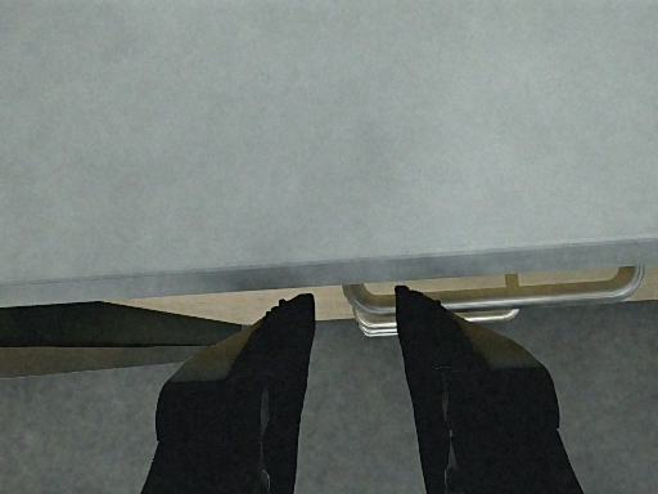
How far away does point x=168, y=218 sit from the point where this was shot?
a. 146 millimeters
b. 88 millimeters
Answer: b. 88 millimeters
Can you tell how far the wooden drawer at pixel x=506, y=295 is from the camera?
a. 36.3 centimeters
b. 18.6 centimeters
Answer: b. 18.6 centimeters
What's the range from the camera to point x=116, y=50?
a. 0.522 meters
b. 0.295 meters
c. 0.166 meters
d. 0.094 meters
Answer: d. 0.094 meters
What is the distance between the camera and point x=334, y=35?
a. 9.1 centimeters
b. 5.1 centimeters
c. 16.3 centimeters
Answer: a. 9.1 centimeters
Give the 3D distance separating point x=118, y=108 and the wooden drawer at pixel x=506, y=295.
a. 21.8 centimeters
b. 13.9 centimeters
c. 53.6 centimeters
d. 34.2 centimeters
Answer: b. 13.9 centimeters
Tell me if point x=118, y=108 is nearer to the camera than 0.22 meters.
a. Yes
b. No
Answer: a. Yes
